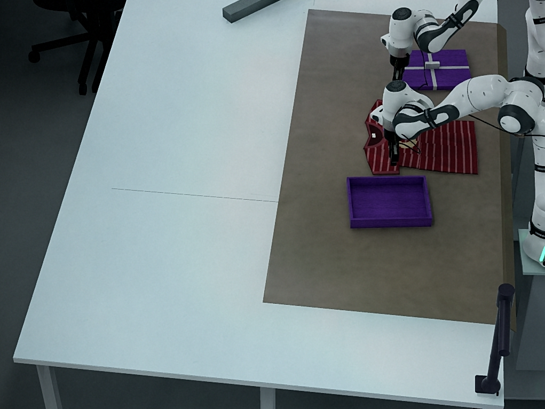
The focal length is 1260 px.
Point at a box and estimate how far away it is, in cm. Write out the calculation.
Pixel: (395, 191)
Edge pixels: (348, 202), (429, 200)
Span in pixels = √((429 − 348)² + (202 − 200)²) = 81 px
True span ≈ 28.8 cm
Distance = focal length × true span / span in pixels = 1260 × 28.8 / 81 = 448.0 cm
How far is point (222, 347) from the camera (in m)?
4.042
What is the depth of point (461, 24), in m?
4.550
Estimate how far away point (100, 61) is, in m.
6.171
